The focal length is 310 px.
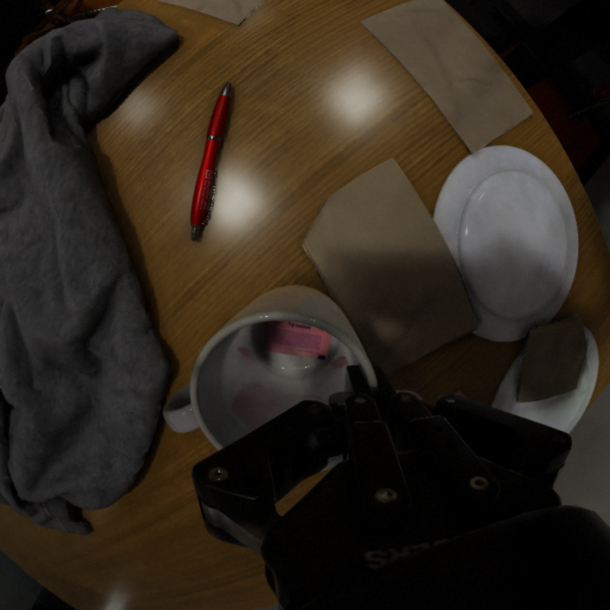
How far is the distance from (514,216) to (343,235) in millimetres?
159

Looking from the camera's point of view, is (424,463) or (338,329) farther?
(338,329)

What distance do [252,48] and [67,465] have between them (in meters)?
0.46

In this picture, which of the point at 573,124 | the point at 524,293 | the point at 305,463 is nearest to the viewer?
the point at 305,463

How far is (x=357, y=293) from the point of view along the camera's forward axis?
9.92 inches

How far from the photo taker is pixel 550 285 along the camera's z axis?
0.796 ft

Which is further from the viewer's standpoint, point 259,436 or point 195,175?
point 195,175

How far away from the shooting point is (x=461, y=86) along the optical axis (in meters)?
0.21

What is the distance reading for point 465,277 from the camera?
24.5 centimetres

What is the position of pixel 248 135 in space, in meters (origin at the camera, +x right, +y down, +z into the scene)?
(-0.046, -0.137, 0.225)

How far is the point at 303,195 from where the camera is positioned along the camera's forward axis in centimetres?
23.7

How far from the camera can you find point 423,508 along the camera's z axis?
64 mm

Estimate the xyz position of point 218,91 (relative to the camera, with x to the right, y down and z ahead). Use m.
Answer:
(-0.073, -0.180, 0.216)

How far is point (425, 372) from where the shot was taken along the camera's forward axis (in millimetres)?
271

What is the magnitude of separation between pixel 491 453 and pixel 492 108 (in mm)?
288

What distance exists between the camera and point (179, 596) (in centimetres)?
36.9

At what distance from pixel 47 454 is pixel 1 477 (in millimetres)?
116
